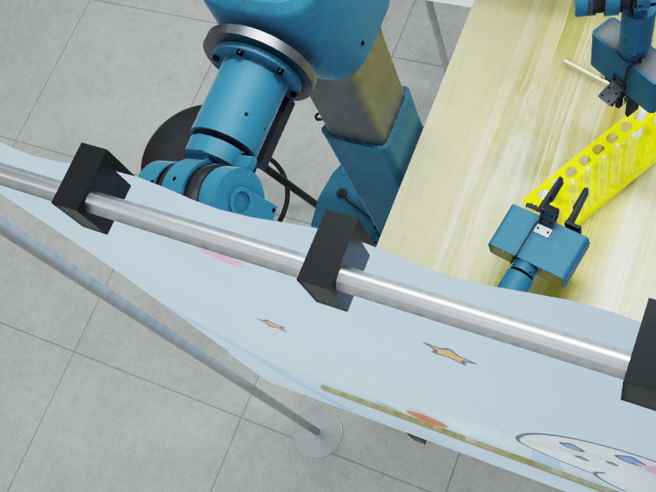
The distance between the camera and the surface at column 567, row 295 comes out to 1.59 m.
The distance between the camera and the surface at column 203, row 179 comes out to 1.18 m.
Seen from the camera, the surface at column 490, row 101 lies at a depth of 1.78 m.
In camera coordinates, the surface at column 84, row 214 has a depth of 0.75 m.
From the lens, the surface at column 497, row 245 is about 1.50 m away.
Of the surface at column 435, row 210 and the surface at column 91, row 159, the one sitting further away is the surface at column 435, row 210.
